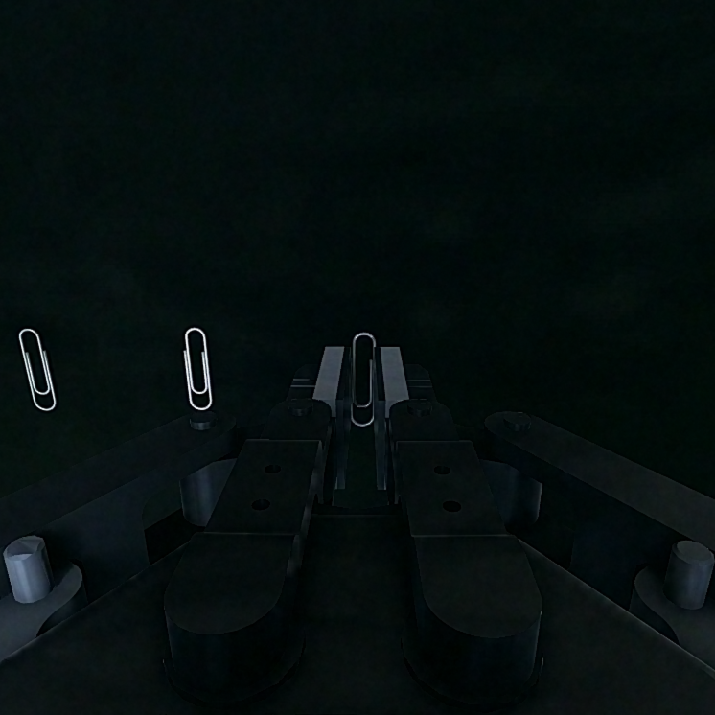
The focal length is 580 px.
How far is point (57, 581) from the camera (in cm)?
8.2
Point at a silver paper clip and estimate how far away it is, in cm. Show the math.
Location: (34, 386)
Edge pixels: (28, 327), (47, 411)
Apparent size = sqrt((47 - 28)^2 + (411 - 327)^2) = 86 px
True size ≈ 2.8 cm
Depth = focal length * true size / apparent size = 580 * 2.8 / 86 = 18.9 cm
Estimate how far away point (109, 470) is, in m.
0.096
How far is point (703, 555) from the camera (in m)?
0.076
